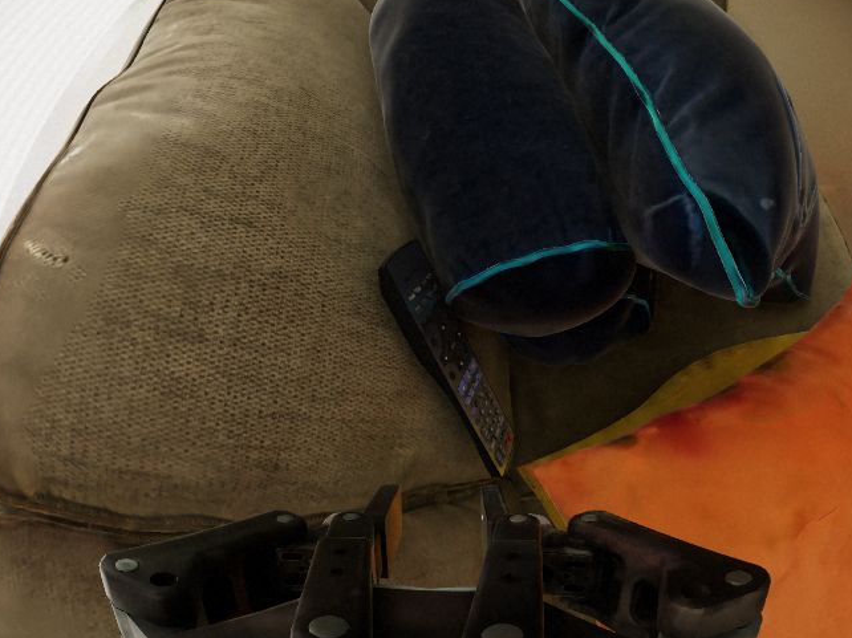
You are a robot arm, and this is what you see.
With respect to the gripper, is the remote @ (418,299) located on the left or on the right?
(a) right
(b) left

b

The spot at (355,316): still ahead of the fingertips after they advance 6in in the direction they face?
(a) Yes
(b) No

b

Quick one: fingertip distance to the dark blue cushion @ (434,40)?
(a) 20in
(b) 11in
(c) 6in

b

How do I reposition the tool tip sideways and up or down so it's aimed at the spot at (182,112)?
(a) 7in to the right; 8in down
(b) 7in to the left; 8in down
(c) 7in to the left; 8in up
(d) 7in to the right; 8in up

c

Looking at the image, how far left or right of the fingertips is the spot at (355,316)?
(a) 2in to the right
(b) 2in to the left

b

